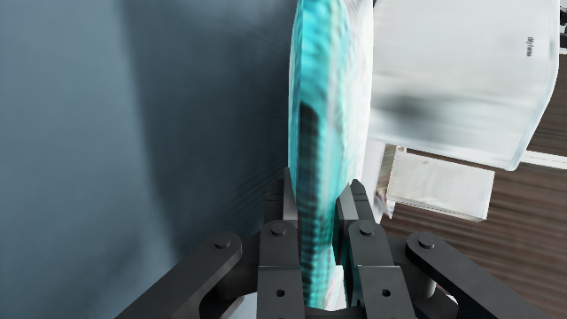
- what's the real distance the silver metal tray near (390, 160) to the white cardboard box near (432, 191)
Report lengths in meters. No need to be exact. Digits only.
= 0.09
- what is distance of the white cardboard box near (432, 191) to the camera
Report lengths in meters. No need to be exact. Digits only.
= 0.74
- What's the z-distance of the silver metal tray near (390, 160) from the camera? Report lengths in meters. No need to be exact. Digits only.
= 0.75
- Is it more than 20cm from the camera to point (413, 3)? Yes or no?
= yes
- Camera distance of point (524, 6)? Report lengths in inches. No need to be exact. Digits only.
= 15
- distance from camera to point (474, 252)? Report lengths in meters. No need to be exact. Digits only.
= 1.31
